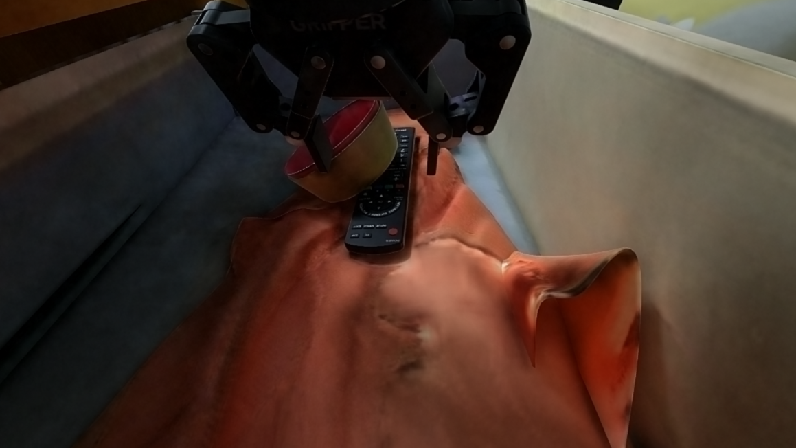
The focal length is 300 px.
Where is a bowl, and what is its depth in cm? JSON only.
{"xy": [379, 156], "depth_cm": 28.1}
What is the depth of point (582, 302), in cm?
19.8
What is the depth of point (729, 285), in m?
0.124
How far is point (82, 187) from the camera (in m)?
0.256
